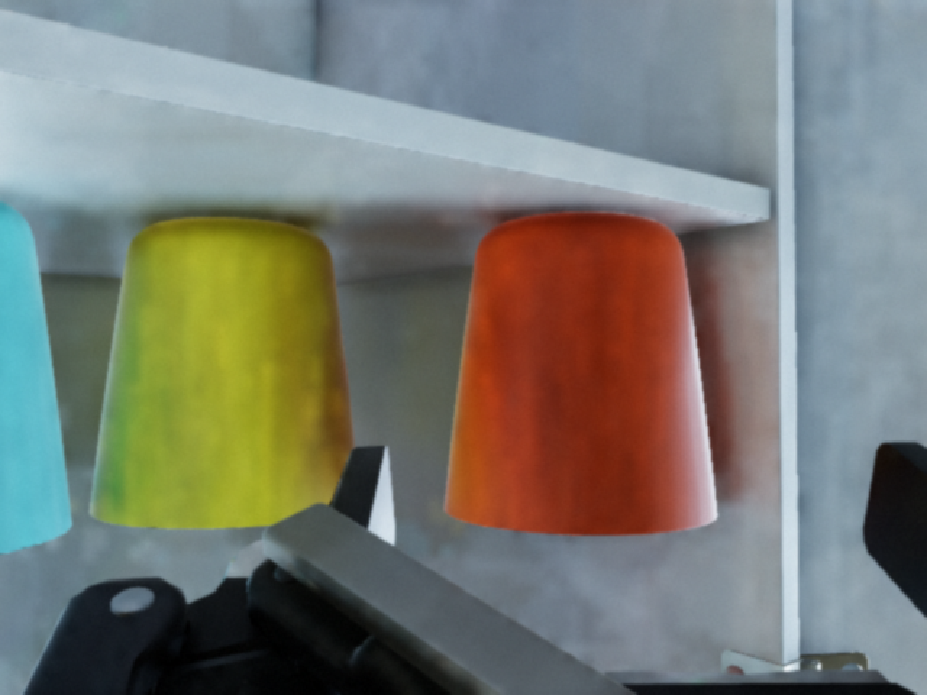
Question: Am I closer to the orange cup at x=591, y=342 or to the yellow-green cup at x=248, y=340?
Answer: It's the orange cup.

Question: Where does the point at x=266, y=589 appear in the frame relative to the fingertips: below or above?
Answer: In the frame, the point at x=266, y=589 is below the fingertips.

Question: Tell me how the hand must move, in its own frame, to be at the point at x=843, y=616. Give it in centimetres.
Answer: In the gripper's own frame, the offset from the fingertips to the point at x=843, y=616 is 8.1 cm to the right, 8.2 cm down and 6.0 cm forward.

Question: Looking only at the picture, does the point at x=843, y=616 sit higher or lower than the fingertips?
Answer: In the picture, the point at x=843, y=616 appears lower than the fingertips.

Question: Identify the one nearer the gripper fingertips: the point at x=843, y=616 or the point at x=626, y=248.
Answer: That would be the point at x=626, y=248.

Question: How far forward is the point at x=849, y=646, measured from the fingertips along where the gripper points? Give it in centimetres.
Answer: About 5.7 cm.

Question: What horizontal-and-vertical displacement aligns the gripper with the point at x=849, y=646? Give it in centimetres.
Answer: You'd go 8.3 cm to the right and 9.1 cm down.

